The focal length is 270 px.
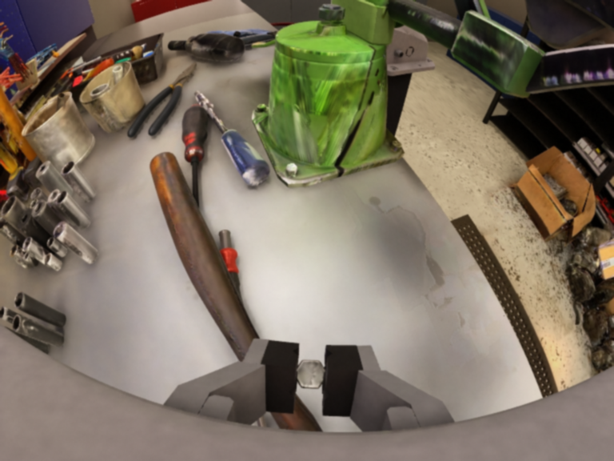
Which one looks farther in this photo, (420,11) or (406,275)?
(406,275)

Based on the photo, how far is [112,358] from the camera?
0.589 feet

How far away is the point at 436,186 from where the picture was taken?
4.879ft

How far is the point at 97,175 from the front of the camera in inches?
11.68

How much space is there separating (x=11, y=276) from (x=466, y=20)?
545 millimetres

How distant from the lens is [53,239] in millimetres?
215

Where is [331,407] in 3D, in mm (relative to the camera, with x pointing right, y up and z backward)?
(7, -51, -66)

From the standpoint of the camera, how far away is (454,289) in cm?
22.0

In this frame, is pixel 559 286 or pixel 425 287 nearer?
pixel 425 287

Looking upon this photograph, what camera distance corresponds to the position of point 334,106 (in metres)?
0.23

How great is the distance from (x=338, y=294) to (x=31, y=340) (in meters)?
0.31

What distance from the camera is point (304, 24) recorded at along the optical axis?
0.24 m

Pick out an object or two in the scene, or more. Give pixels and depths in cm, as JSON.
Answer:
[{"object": "green machine", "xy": [334, 86], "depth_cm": 21.5}, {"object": "open box", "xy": [542, 210], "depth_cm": 118.6}, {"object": "metal socket", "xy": [77, 216], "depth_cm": 23.2}, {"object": "brown handled ball peen hammer", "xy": [184, 218], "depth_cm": 21.2}, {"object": "small silver hexagonal nut", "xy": [308, 369], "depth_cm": 8.0}]

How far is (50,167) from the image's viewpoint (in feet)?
0.76

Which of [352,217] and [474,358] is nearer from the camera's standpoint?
[474,358]

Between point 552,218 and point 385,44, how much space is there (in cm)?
164.2

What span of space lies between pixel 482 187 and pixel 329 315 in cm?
172.1

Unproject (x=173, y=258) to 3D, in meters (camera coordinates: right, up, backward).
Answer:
(-0.125, -0.027, -0.234)
